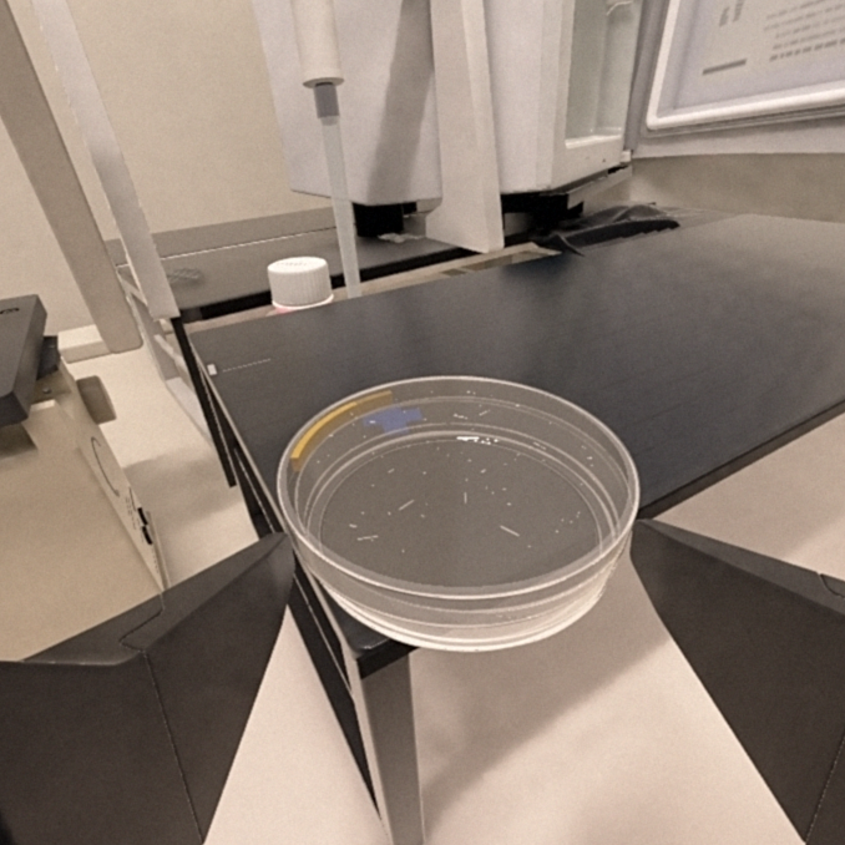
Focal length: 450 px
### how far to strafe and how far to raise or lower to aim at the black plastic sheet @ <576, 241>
130 mm right and 104 mm up

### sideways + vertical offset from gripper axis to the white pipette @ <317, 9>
65 mm left and 214 mm up

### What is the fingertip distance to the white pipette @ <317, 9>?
326 mm

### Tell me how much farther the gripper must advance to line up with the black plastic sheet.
334 mm

